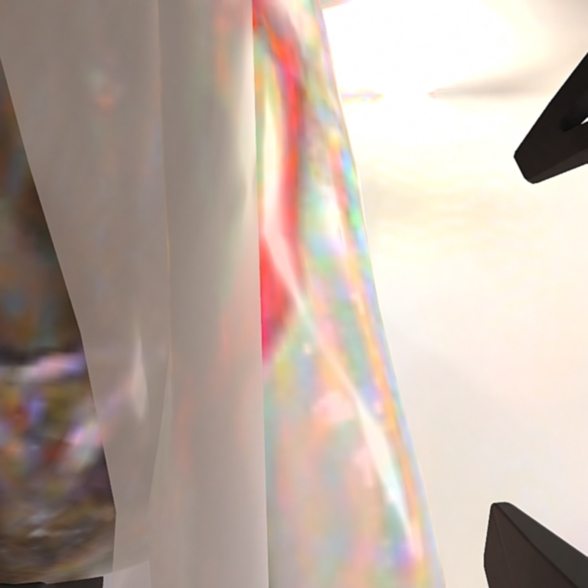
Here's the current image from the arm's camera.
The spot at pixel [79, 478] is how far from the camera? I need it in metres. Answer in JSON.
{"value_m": 0.072}
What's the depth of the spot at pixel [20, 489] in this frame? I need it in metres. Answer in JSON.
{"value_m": 0.071}
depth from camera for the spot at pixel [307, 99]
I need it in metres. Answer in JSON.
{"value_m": 0.078}
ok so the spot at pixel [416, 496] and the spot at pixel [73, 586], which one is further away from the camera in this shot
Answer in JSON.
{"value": "spot at pixel [73, 586]"}
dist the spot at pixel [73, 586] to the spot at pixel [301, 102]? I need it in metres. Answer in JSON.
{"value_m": 0.075}
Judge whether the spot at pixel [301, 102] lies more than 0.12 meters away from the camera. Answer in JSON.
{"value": false}
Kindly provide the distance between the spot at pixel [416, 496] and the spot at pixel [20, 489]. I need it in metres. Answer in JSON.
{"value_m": 0.043}
